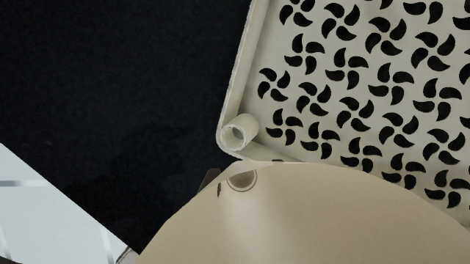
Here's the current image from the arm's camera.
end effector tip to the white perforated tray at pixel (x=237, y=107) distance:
181 millimetres
